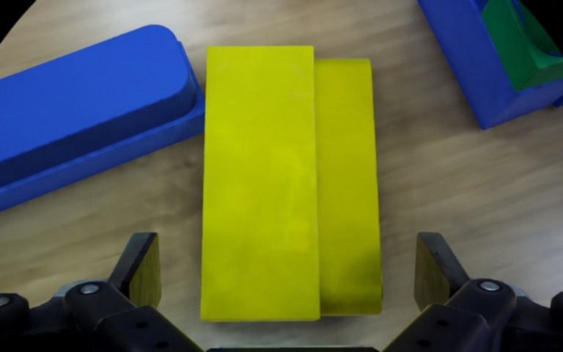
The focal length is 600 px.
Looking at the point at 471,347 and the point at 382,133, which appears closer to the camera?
the point at 471,347

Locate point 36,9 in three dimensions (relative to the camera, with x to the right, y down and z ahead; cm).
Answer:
(-10.3, -6.9, 24.9)

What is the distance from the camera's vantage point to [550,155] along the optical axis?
0.234 metres

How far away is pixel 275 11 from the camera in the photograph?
0.819 ft

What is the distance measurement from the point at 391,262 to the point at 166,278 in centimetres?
8.4

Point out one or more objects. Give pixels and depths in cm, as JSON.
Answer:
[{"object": "long blue toy brick", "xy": [111, 96], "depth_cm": 19.7}]

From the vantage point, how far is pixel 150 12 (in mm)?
249

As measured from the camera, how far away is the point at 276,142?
0.202m

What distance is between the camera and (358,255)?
0.637 ft

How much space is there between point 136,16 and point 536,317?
191mm

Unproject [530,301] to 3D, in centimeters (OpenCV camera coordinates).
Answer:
(6.0, 3.0, 14.3)

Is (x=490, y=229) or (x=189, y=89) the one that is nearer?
(x=189, y=89)

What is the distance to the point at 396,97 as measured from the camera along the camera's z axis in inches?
9.46

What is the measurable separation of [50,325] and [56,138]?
79 millimetres

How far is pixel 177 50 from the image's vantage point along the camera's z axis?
7.93 inches

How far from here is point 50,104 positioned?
196 millimetres

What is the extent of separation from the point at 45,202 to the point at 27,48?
66 mm

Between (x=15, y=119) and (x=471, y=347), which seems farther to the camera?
(x=15, y=119)
